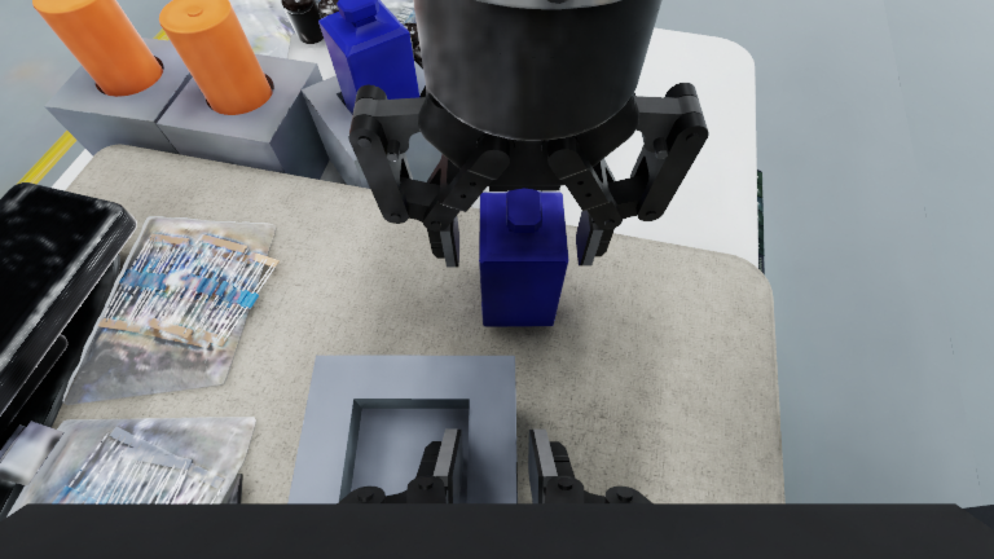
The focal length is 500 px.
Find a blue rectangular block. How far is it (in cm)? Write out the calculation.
Position in the image: (511, 278)
Opposite edges: (478, 259), (567, 256)
Apparent span = √((567 − 478)² + (259 − 256)²) = 89 px
Actual span ≈ 4.4 cm
Distance from the camera = focal length × actual span / apparent span = 500 × 4.4 / 89 = 24.7 cm
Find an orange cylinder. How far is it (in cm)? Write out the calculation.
Position in the image: (121, 64)
Opposite edges: (75, 57), (125, 15)
Apparent span = √((125 − 75)² + (57 − 15)²) = 65 px
Actual span ≈ 4.6 cm
Distance from the camera = focal length × actual span / apparent span = 500 × 4.6 / 65 = 35.4 cm
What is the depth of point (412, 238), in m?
0.35
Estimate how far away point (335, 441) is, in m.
0.20
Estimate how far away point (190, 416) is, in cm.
28.6
